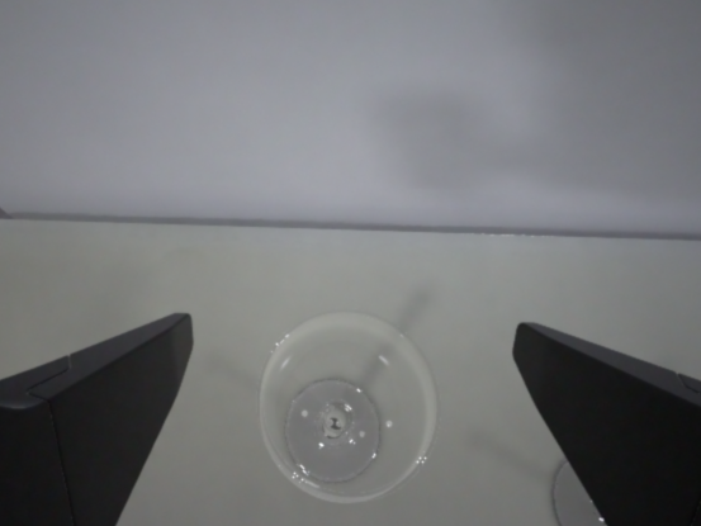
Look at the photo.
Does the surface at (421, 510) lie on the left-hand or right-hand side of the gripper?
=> right
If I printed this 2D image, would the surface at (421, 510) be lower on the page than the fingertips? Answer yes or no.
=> yes
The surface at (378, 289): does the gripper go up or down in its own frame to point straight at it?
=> down
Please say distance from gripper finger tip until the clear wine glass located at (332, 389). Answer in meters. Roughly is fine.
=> 0.08 m
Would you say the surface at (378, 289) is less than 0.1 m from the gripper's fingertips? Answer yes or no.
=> no
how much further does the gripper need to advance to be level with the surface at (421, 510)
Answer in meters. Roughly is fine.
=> 0.07 m
